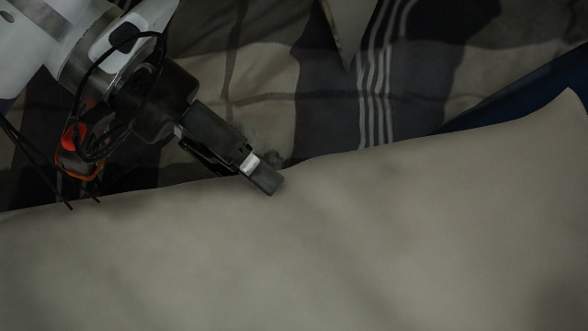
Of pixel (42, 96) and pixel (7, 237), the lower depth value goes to pixel (7, 237).
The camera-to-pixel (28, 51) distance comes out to 1.35 m.
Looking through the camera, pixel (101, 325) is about 1.35 m away.
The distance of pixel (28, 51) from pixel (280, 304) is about 0.30 m.
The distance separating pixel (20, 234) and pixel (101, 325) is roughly 0.14 m.
